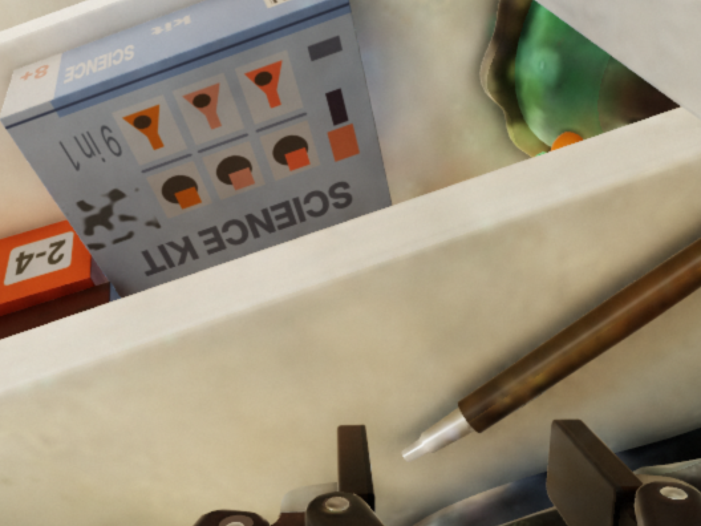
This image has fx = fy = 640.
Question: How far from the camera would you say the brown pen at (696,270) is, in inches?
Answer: About 6.8in

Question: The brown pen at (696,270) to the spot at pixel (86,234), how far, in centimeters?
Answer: About 32.8cm

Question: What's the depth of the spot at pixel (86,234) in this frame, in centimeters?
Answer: About 38.6cm

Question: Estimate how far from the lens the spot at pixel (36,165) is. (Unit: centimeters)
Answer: About 35.5cm

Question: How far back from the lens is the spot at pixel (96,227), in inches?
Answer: About 15.2in

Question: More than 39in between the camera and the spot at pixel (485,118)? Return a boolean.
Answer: False

